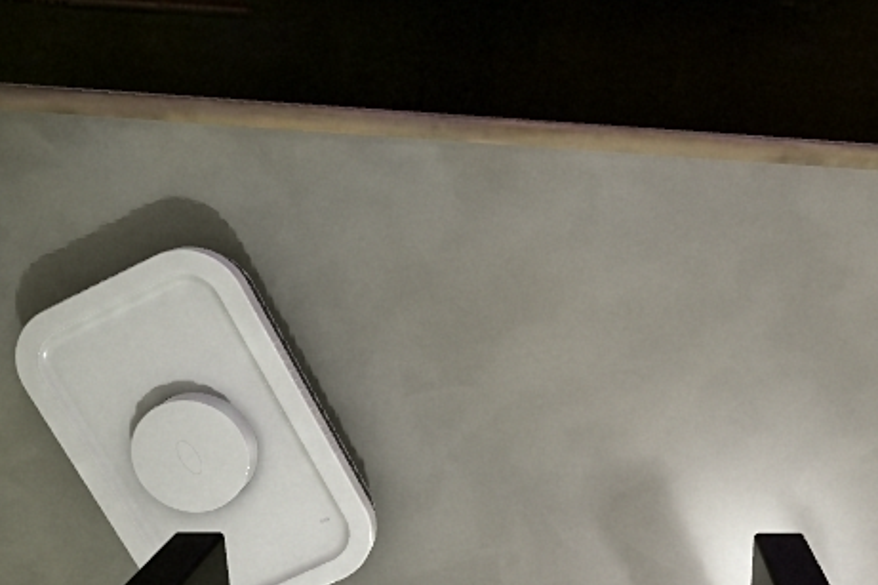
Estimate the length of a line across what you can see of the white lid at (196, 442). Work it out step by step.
Physical span ~ 10.8 cm
Edge pixels: (95, 499), (306, 381)
Apparent span = sqrt((306 - 95)**2 + (499 - 381)**2) = 242 px
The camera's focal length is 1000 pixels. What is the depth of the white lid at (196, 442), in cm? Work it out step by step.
Depth = focal length * physical span / apparent span = 1000 * 10.8 / 242 = 44.6 cm
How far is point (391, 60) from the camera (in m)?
1.135
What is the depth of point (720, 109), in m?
1.151
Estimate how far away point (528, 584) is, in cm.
48.4
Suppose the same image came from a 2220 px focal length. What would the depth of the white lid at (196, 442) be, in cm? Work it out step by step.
Depth = focal length * physical span / apparent span = 2220 * 10.8 / 242 = 99.1 cm
